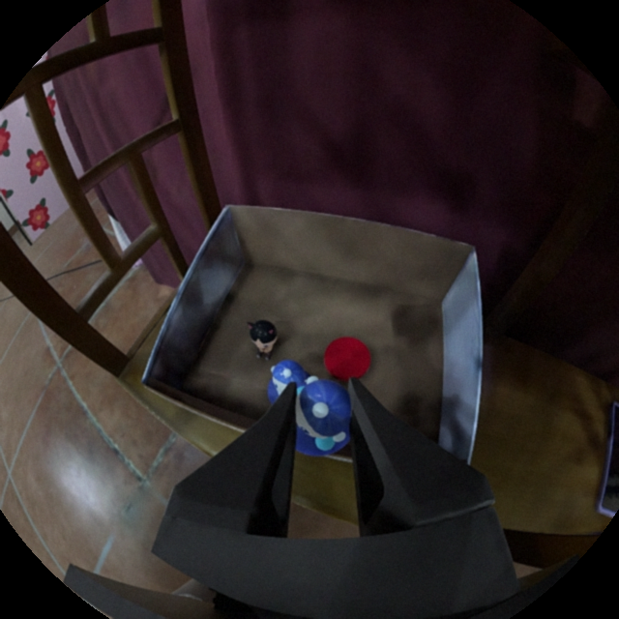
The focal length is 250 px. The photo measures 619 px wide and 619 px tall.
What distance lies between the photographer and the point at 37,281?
0.378 feet

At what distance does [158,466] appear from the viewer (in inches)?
18.37

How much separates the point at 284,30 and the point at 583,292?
442mm

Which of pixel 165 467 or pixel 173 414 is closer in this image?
pixel 173 414

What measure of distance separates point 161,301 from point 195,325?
637 mm

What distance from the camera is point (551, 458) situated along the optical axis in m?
0.157

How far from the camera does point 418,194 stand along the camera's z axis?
0.736 feet

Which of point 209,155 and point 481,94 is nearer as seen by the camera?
point 481,94

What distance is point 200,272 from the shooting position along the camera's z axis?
23.1 cm

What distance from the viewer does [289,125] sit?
0.781 feet

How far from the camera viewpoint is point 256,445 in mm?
60

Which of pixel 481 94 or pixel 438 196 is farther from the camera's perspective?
pixel 438 196

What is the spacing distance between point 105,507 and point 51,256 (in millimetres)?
1519

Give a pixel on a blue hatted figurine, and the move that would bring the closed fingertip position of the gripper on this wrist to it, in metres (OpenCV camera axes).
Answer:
(318, 429), offset (-0.002, 0.012, -0.017)

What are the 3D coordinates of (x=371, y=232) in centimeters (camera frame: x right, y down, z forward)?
(6.1, -7.5, 23.4)

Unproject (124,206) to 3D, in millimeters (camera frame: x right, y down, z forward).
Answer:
(-433, -241, 449)

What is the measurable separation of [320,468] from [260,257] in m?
0.244

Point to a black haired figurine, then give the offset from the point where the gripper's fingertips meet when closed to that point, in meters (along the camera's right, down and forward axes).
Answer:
(257,329), offset (-0.051, -0.020, 0.107)

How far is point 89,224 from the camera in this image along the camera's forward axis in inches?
5.92
